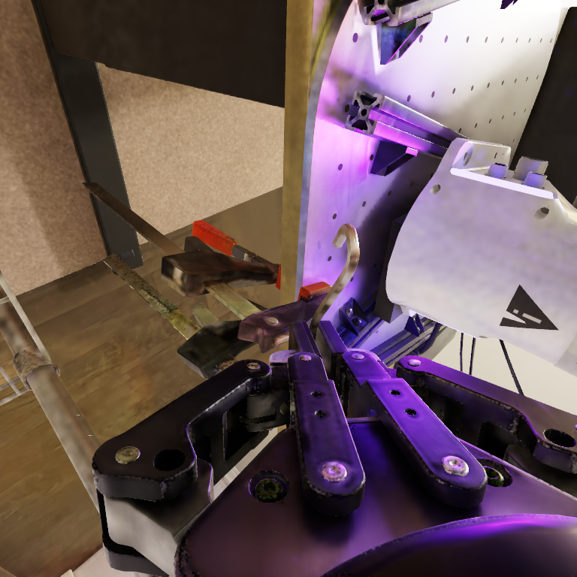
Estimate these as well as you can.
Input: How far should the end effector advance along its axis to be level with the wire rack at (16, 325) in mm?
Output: Looks like 227 mm.
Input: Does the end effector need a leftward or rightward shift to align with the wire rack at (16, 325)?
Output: I'm going with left.
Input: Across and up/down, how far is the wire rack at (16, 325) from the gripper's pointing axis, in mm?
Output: Move the gripper 268 mm left and 69 mm down.
